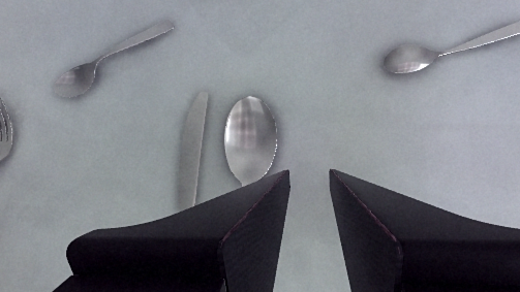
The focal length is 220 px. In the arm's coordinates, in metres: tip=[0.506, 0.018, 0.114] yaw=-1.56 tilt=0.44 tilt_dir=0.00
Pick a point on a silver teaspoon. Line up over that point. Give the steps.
Silver teaspoon: at (418, 61)
Spot straight below the gripper: (310, 176)
Offset right in the picture ≈ 0.088 m
Offset up in the picture ≈ 0.089 m
Picture right, in the arm's axes = (cos(yaw), sin(yaw)) = (cos(-1.56), sin(-1.56)) = (0.011, -1.000)
Picture up, in the arm's axes = (-sin(yaw), cos(yaw)) = (1.000, 0.011)
Move = offset right · picture right + offset up · picture up = 0.088 · (0.011, -1.000) + 0.089 · (1.000, 0.011) = (0.090, -0.087) m
New position = tip + move = (0.506, 0.018) + (0.090, -0.087) = (0.596, -0.069) m
Distance to move = √(0.090² + (-0.087)²) = 0.125 m
Lined up before the move (within 0.02 m)? 0.125 ≥ 0.02, so no
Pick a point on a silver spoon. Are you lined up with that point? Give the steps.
Silver spoon: at (240, 142)
Spot straight below the gripper: (310, 176)
Offset right in the picture ≈ -0.059 m
Offset up in the picture ≈ 0.029 m
Picture right, in the arm's axes = (cos(yaw), sin(yaw)) = (cos(-1.56), sin(-1.56)) = (0.011, -1.000)
Picture up, in the arm's axes = (-sin(yaw), cos(yaw)) = (1.000, 0.011)
Move = offset right · picture right + offset up · picture up = -0.059 · (0.011, -1.000) + 0.029 · (1.000, 0.011) = (0.028, 0.059) m
New position = tip + move = (0.506, 0.018) + (0.028, 0.059) = (0.534, 0.077) m
Distance to move = √(0.028² + 0.059²) = 0.065 m
Lined up (within 0.02 m)? 0.065 ≥ 0.02, so no
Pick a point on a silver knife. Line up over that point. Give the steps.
Silver knife: at (191, 173)
Spot straight below the gripper: (310, 176)
Offset right in the picture ≈ -0.100 m
Offset up in the picture ≈ 0.004 m
Picture right, in the arm's axes = (cos(yaw), sin(yaw)) = (cos(-1.56), sin(-1.56)) = (0.011, -1.000)
Picture up, in the arm's axes = (-sin(yaw), cos(yaw)) = (1.000, 0.011)
Move = offset right · picture right + offset up · picture up = -0.100 · (0.011, -1.000) + 0.004 · (1.000, 0.011) = (0.003, 0.100) m
New position = tip + move = (0.506, 0.018) + (0.003, 0.100) = (0.509, 0.118) m
Distance to move = √(0.003² + 0.100²) = 0.100 m
Lined up before the move (within 0.02 m)? 0.100 ≥ 0.02, so no
